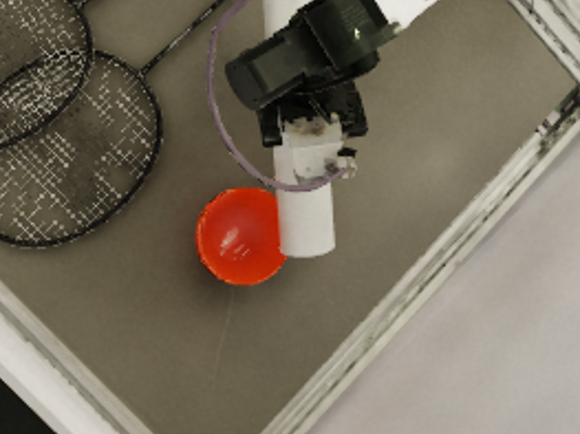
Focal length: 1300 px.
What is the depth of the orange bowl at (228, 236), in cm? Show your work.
Actual size: about 11.4 cm
Opposite edges: (232, 189), (247, 283)
Size in pixels = sqrt((247 - 232)^2 + (283 - 189)^2) = 95 px
Distance from the camera = focal length * actual size / size in pixels = 1300 * 11.4 / 95 = 156.0 cm
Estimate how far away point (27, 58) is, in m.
1.546
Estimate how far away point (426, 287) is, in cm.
174.6
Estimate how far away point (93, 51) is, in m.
1.563
